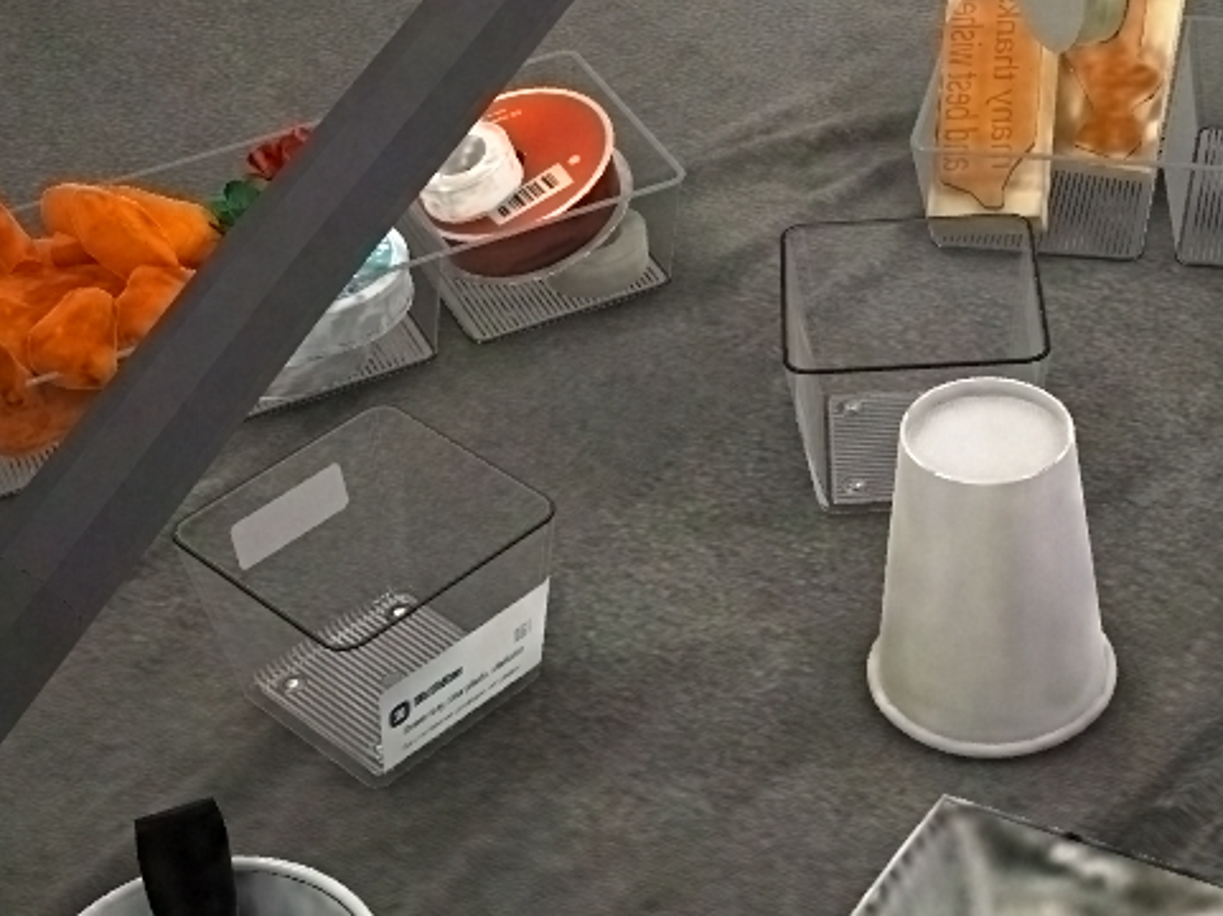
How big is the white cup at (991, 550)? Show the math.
True size ≈ 13.4 cm
Opposite edges: (991, 376), (991, 757)
Size in the image = 757 − 376 = 381 px
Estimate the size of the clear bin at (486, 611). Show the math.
True size ≈ 13.2 cm
Opposite edges: (239, 679), (545, 493)
Size in the image = √((545 − 239)² + (679 − 493)²) = 358 px
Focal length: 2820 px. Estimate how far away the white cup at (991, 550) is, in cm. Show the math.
Depth = focal length × true size ÷ size in the image = 2820 × 13.4 ÷ 381 = 99.2 cm
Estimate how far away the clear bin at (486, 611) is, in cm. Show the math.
Depth = focal length × true size ÷ size in the image = 2820 × 13.2 ÷ 358 = 104.0 cm
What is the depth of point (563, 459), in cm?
115.3
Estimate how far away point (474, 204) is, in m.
1.220
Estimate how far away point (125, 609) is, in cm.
108.7
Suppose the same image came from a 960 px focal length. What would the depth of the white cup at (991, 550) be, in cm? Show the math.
Depth = focal length × true size ÷ size in the image = 960 × 13.4 ÷ 381 = 33.8 cm
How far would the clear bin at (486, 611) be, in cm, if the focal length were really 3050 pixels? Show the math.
Depth = focal length × true size ÷ size in the image = 3050 × 13.2 ÷ 358 = 112.5 cm
